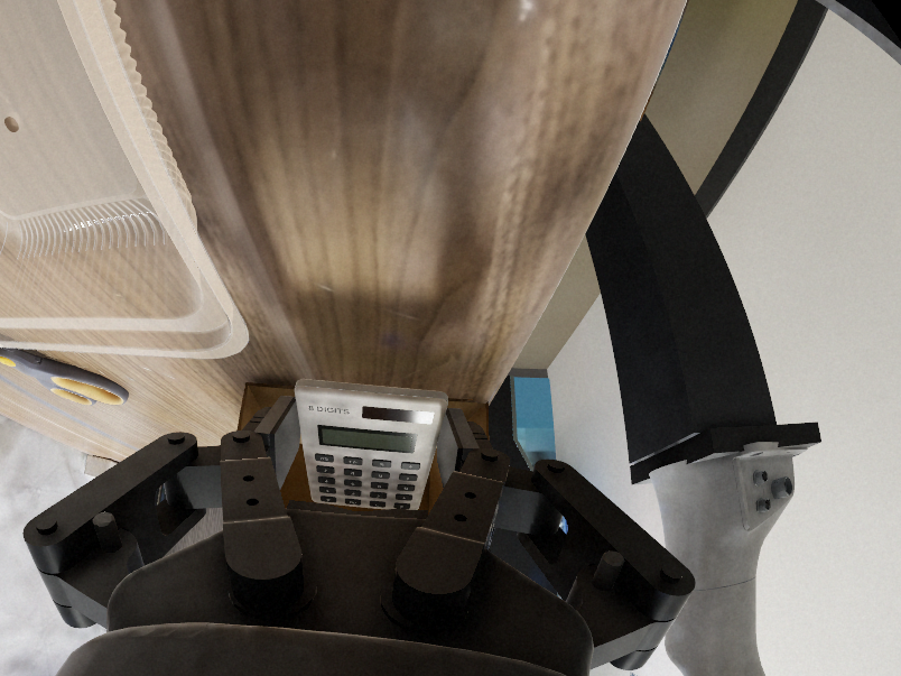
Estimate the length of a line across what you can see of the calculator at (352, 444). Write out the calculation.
Real size ≈ 5.4 cm
Opposite edges: (301, 440), (434, 452)
Size in pixels = √((434 − 301)² + (452 − 440)²) = 134 px
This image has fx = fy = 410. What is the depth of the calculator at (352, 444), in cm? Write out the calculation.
Distance from the camera = focal length × real size ÷ size in pixels = 410 × 5.4 ÷ 134 = 16.5 cm
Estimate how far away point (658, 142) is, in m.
0.53
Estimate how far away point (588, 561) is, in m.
0.08
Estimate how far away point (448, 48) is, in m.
0.07
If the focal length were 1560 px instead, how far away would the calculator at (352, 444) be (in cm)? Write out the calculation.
Distance from the camera = focal length × real size ÷ size in pixels = 1560 × 5.4 ÷ 134 = 62.9 cm
